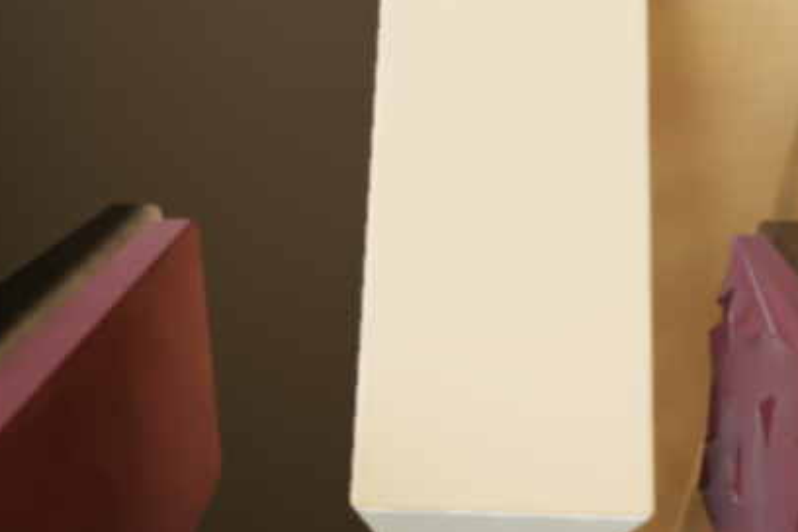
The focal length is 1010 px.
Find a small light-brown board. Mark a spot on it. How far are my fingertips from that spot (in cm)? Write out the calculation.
Where the fingertips would meet: at (455, 358), depth ~ 7.7 cm
Small light-brown board: at (474, 419), depth ~ 6.2 cm
Ahead = object depth - fingertip depth = 6.2 - 7.7 = -1.5 cm
Right of the fingertips ~ 0.1 cm
Down from the fingertips ~ 0.4 cm
Distance = sqrt(ahead**2 + right**2 + down**2) = sqrt((-1.5)**2 + 0.1**2 + 0.4**2) = 1.6 cm
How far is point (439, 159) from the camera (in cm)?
6.7
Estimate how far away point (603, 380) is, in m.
0.063
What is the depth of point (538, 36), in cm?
6.9
